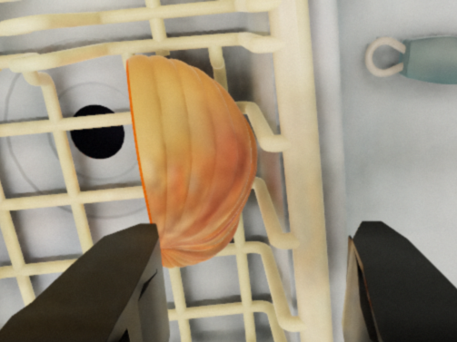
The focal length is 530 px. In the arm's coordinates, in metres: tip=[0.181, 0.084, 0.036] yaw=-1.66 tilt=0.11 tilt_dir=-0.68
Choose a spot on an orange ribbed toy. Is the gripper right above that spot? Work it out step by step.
Orange ribbed toy: pixel (198, 140)
Spot straight below the gripper: (247, 194)
Error right in the picture ≈ -0.012 m
Error up in the picture ≈ 0.019 m
Picture right, in the arm's axes = (cos(yaw), sin(yaw)) = (cos(-1.66), sin(-1.66)) = (-0.089, -0.996)
Picture up, in the arm's axes = (-sin(yaw), cos(yaw)) = (0.996, -0.089)
Move = error right × picture right + error up × picture up = -0.012 × (-0.089, -0.996) + 0.019 × (0.996, -0.089) = (0.020, 0.010) m
Target = tip + move = (0.181, 0.084) + (0.020, 0.010) = (0.201, 0.094) m
Distance to move = √(0.020² + 0.010²) = 0.022 m
Lined up (within 0.02 m)? 0.022 ≥ 0.02, so no
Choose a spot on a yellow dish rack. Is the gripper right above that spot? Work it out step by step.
Yellow dish rack: pixel (298, 166)
Spot straight below the gripper: (247, 194)
Error right in the picture ≈ 0.011 m
Error up in the picture ≈ 0.014 m
Picture right, in the arm's axes = (cos(yaw), sin(yaw)) = (cos(-1.66), sin(-1.66)) = (-0.089, -0.996)
Picture up, in the arm's axes = (-sin(yaw), cos(yaw)) = (0.996, -0.089)
Move = error right × picture right + error up × picture up = 0.011 × (-0.089, -0.996) + 0.014 × (0.996, -0.089) = (0.013, -0.012) m
Target = tip + move = (0.181, 0.084) + (0.013, -0.012) = (0.194, 0.072) m
Distance to move = √(0.013² + (-0.012)²) = 0.018 m
Lined up (within 0.02 m)? 0.018 < 0.02, so yes
